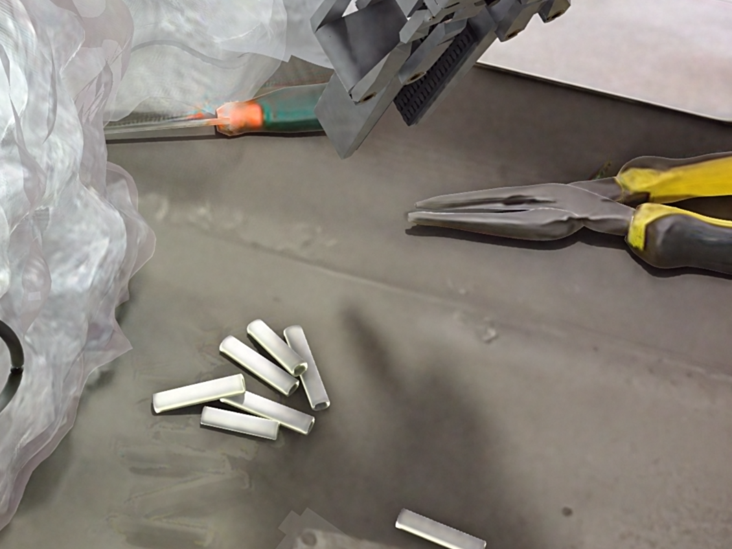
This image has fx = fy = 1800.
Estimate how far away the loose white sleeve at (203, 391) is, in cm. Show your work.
True span ≈ 3.7 cm
Opposite edges: (152, 403), (244, 383)
Span in the image = √((244 − 152)² + (403 − 383)²) = 94 px
Distance = focal length × true span ÷ span in the image = 1800 × 3.7 ÷ 94 = 70.9 cm
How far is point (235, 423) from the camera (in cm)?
69.7
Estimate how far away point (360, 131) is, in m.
0.629
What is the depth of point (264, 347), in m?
0.723
